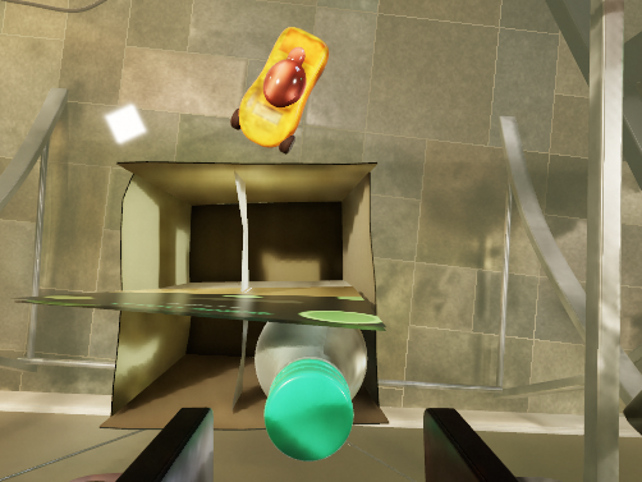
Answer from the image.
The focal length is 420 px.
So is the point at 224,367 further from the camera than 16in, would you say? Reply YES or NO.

NO

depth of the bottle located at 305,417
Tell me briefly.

About 5in.

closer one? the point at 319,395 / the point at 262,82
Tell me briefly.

Should be the point at 319,395.

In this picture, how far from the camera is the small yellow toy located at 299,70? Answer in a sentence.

It's about 10in away.

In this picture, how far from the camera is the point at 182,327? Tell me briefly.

10in.

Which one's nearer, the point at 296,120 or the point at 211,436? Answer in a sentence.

The closer one is the point at 211,436.

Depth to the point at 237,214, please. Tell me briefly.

Roughly 11in.

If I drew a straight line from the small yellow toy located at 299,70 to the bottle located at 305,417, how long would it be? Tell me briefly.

Straight line: 8in.

